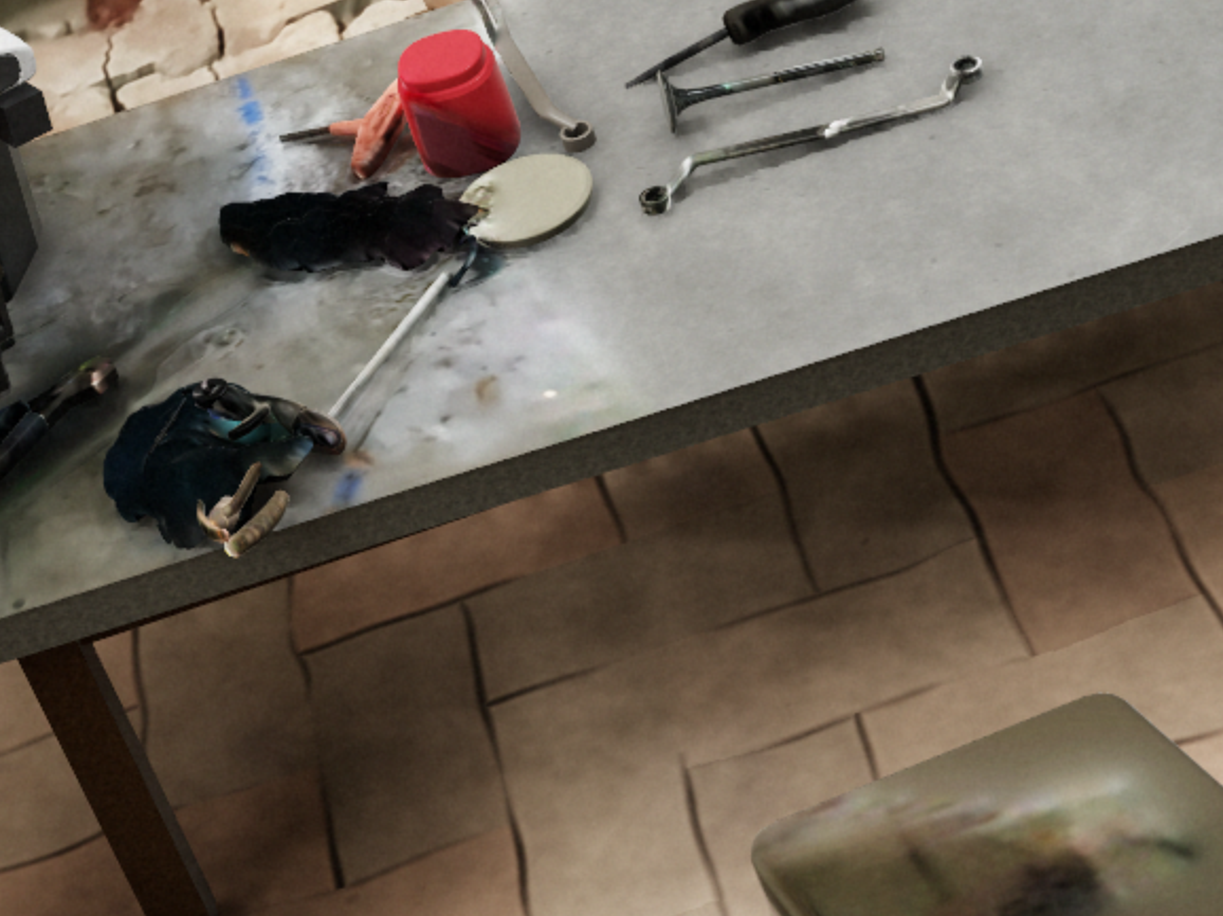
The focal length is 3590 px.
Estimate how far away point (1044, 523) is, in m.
2.274
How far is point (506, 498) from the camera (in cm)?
198.9
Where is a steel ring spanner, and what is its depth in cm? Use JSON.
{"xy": [917, 106], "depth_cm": 212.5}
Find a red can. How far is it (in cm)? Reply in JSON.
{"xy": [479, 117], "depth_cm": 218.5}
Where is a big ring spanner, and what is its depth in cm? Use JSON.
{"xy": [523, 81], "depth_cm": 224.7}
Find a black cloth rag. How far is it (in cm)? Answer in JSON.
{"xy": [426, 216], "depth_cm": 215.6}
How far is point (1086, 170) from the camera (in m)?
2.040
